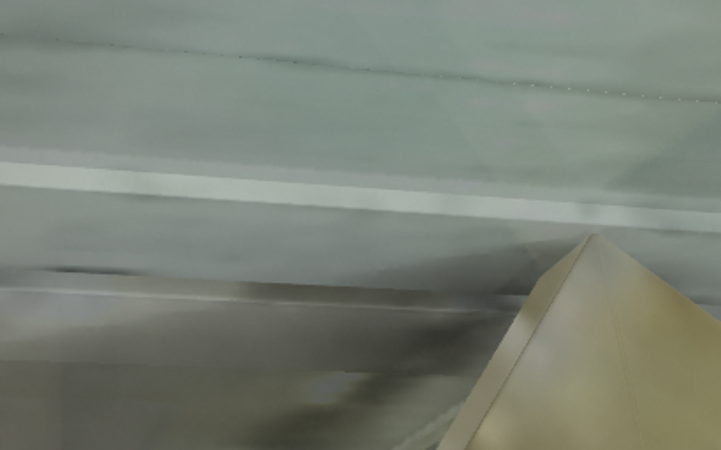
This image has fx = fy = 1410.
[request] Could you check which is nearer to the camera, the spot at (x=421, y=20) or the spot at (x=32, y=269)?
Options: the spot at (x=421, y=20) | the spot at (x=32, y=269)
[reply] the spot at (x=421, y=20)
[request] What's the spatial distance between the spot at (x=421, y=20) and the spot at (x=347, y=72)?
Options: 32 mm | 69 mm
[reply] 32 mm
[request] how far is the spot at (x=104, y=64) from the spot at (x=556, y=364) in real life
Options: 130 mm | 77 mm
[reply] 130 mm
